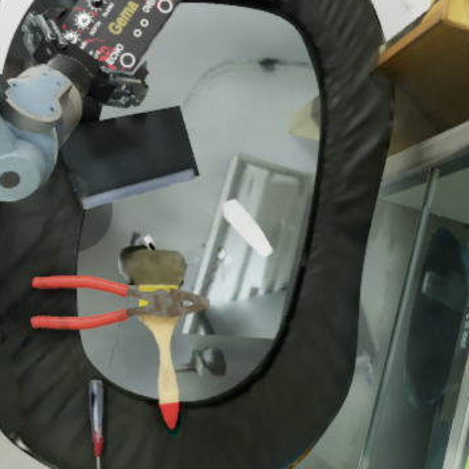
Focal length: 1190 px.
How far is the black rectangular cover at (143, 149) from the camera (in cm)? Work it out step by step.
Real span ≈ 14.2 cm
Edge pixels: (66, 171), (188, 137)
Span in pixels = √((188 − 66)² + (171 − 137)²) = 127 px
Distance = focal length × real span / span in pixels = 1190 × 14.2 / 127 = 133.1 cm
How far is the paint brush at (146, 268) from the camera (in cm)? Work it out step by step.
Real span ≈ 7.6 cm
Edge pixels: (118, 264), (185, 275)
Span in pixels = √((185 − 118)² + (275 − 264)²) = 68 px
Distance = focal length × real span / span in pixels = 1190 × 7.6 / 68 = 133.0 cm
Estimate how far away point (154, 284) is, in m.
1.33
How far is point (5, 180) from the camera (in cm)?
103.9
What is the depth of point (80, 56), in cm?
124.6
